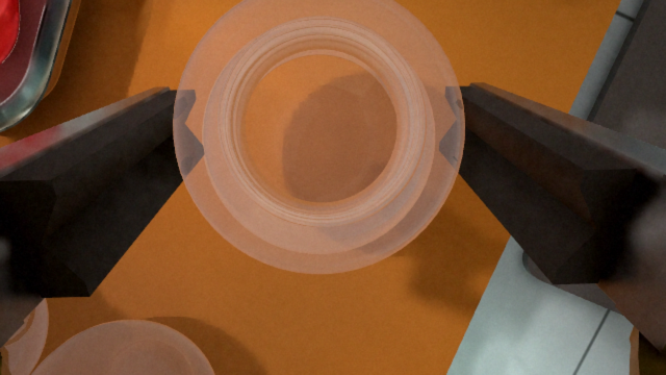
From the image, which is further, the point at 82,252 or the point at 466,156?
the point at 466,156

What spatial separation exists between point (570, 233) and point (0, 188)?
0.085m

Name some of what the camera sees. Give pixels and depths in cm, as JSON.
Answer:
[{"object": "bottle", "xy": [277, 168], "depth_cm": 20.9}]

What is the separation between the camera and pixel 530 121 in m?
0.079

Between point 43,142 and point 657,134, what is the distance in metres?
0.644

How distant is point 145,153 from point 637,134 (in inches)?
23.82

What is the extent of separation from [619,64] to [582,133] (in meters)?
0.556

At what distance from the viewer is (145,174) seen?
88 millimetres

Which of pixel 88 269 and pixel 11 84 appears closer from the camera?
pixel 88 269

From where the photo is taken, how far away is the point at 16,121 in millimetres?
190

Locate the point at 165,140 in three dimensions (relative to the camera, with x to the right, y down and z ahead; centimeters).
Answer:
(-4.4, -1.3, 10.3)

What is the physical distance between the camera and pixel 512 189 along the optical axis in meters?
0.081

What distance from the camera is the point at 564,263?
6.1 centimetres

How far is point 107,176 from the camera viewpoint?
0.072 meters

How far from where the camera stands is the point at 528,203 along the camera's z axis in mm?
75

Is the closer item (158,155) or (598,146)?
(598,146)

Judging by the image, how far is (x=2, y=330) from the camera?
0.054 meters

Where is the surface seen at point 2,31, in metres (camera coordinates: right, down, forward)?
(-0.175, -0.082, 0.207)
